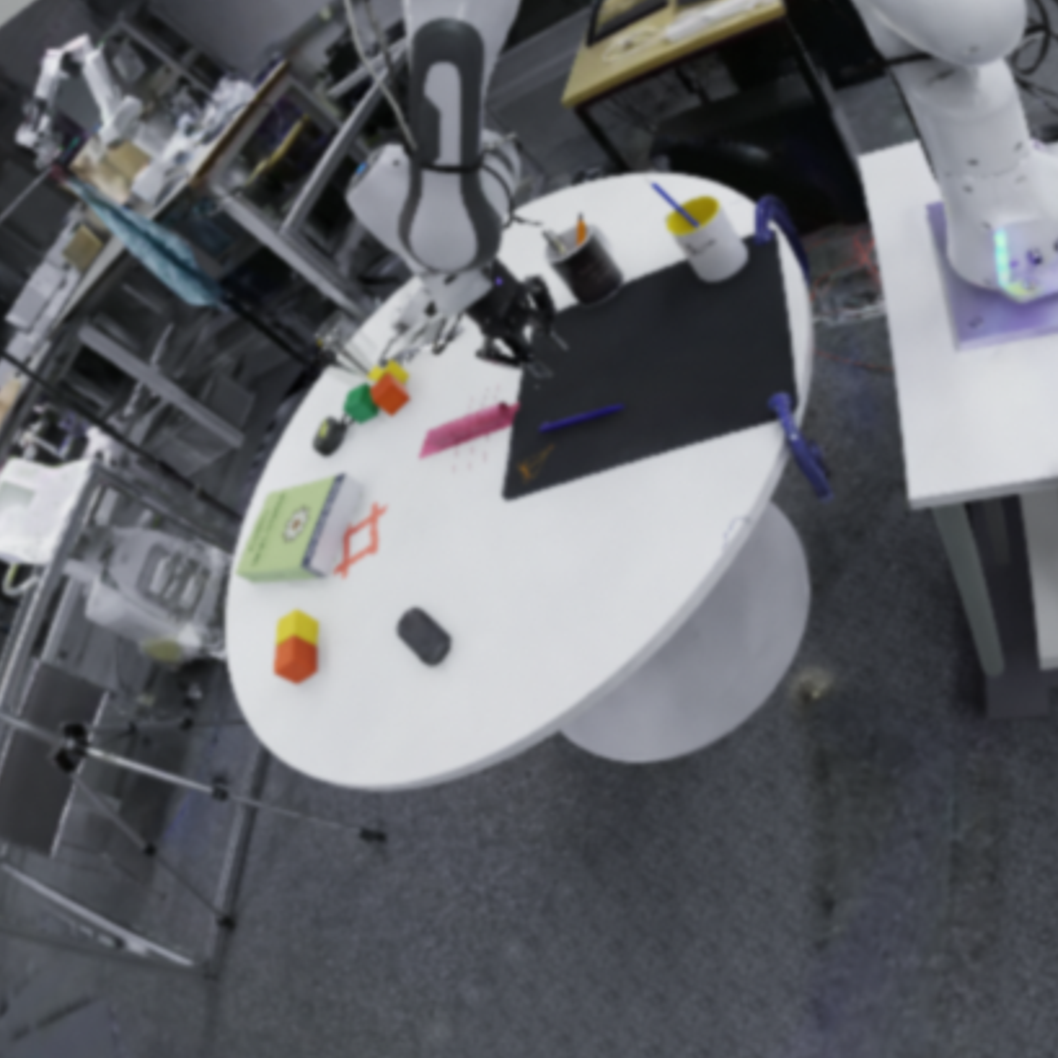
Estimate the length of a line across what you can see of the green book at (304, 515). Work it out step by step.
Real span ≈ 19.6 cm
Endpoints: (278, 581), (319, 478)
Span in the image = √((319 - 278)² + (581 - 478)²) = 111 px
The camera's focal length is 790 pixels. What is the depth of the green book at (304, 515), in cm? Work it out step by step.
Distance = focal length · real span / span in the image = 790 · 19.6 / 111 = 139.5 cm
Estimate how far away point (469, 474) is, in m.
1.157
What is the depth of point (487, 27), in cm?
50.8
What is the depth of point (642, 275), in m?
1.132
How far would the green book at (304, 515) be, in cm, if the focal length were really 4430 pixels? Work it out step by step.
Distance = focal length · real span / span in the image = 4430 · 19.6 / 111 = 782.2 cm
